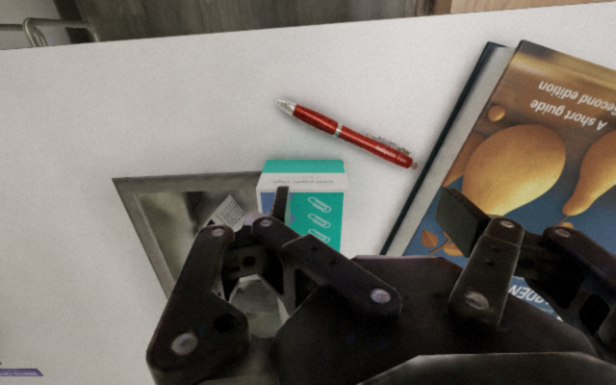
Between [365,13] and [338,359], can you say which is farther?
[365,13]

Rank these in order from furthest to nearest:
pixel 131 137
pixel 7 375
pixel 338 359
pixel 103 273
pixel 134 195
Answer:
pixel 7 375 → pixel 103 273 → pixel 134 195 → pixel 131 137 → pixel 338 359

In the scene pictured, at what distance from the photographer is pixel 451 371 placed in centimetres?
3.9

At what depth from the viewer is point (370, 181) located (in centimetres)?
27.0

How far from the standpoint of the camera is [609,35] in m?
0.204

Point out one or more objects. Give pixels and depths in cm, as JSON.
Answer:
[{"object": "red pen", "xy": [332, 126], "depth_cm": 23.1}]

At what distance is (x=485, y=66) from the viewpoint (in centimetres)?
21.1

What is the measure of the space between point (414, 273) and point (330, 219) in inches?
5.24

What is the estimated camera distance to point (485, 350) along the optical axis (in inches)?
2.62

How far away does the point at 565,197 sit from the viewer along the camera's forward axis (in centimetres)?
22.4

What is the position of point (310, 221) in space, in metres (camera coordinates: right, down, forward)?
(0.002, 0.024, 0.224)

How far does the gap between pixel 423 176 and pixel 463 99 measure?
7.3 cm

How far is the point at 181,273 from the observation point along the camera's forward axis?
0.087 meters

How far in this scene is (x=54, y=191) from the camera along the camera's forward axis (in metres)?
0.286

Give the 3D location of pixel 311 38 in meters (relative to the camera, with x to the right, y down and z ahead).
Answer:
(0.003, -0.117, 0.211)

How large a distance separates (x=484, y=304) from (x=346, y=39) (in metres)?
0.202

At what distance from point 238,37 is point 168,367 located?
0.220 metres

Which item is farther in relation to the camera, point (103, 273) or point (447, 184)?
point (103, 273)
